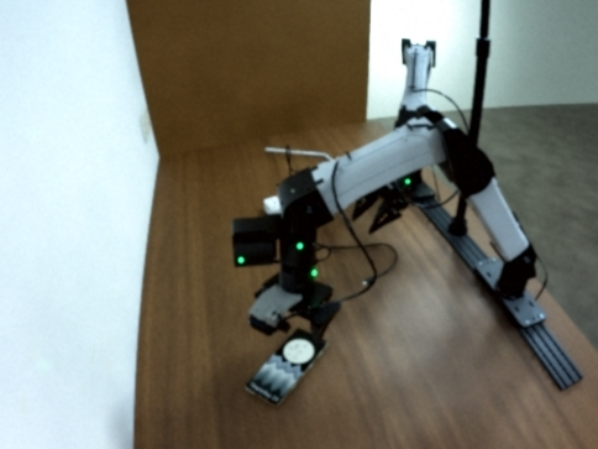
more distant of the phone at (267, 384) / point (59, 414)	phone at (267, 384)
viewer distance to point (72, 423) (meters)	0.40
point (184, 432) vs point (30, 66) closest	point (30, 66)
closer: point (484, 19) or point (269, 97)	point (484, 19)
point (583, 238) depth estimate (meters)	2.08
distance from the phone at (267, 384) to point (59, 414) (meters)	0.37
